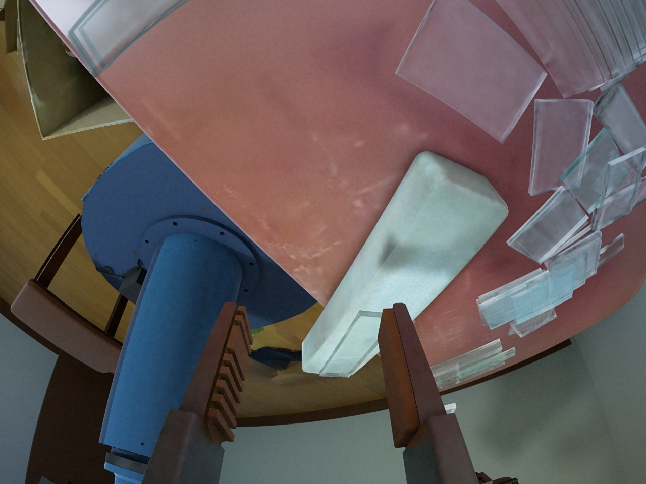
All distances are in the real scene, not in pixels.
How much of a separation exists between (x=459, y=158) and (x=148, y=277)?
18.73 inches

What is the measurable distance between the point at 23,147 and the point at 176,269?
0.81 m

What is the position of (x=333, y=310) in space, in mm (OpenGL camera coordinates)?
(7, -44, -188)

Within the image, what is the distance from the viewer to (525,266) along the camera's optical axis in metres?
0.19

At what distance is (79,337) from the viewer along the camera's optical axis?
1.677 feet

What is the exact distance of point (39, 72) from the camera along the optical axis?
11.47 inches

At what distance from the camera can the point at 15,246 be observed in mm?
841

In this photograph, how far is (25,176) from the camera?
63.0 centimetres

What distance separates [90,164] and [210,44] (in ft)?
2.78

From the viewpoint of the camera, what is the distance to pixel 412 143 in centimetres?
12.6

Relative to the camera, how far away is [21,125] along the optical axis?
1.681 ft

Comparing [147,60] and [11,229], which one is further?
[11,229]

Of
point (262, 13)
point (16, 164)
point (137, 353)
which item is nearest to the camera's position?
point (262, 13)

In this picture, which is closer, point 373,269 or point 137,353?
point 373,269

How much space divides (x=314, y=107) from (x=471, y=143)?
0.08 metres

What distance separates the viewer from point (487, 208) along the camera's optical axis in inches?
4.59

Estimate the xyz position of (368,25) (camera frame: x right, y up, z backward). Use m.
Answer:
(0.017, 0.081, -0.090)
